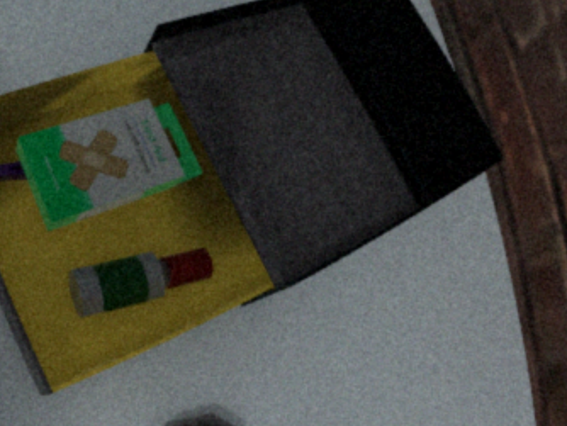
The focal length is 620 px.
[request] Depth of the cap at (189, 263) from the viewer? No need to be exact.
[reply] about 42 cm
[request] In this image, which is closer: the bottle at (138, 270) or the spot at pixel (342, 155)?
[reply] the bottle at (138, 270)
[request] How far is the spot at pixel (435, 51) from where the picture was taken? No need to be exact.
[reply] about 55 cm
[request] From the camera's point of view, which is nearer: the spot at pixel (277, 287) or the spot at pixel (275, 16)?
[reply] the spot at pixel (277, 287)
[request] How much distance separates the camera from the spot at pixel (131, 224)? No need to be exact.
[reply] about 44 cm
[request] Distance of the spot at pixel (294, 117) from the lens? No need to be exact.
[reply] about 47 cm
